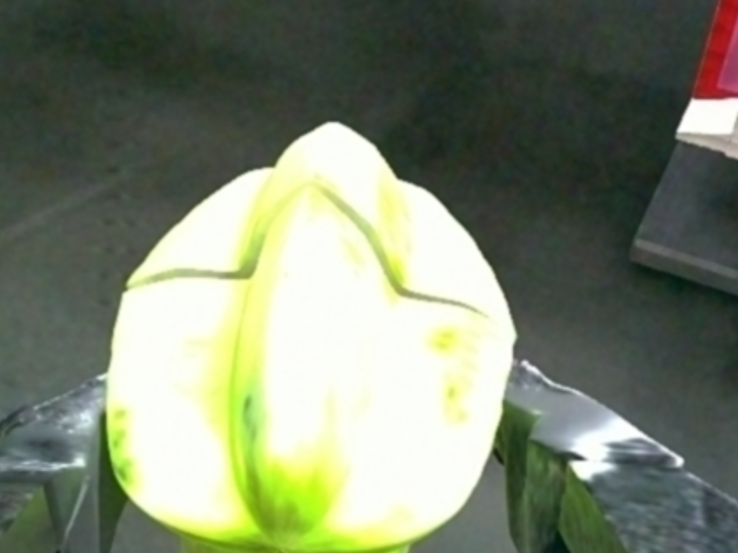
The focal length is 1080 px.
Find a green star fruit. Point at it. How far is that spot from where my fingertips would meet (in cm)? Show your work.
Where the fingertips would meet: at (314, 388), depth ~ 13.8 cm
Green star fruit: at (346, 456), depth ~ 11.3 cm
Forward = object depth - fingertip depth = 11.3 - 13.8 = -2.5 cm
Right of the fingertips ~ 0.4 cm
Down from the fingertips ~ 0.5 cm
Straight-line distance = sqrt(forward**2 + right**2 + down**2) = sqrt((-2.5)**2 + 0.4**2 + 0.5**2) = 2.6 cm
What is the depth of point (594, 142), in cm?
31.6
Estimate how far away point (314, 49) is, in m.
0.346
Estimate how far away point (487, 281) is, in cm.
14.1
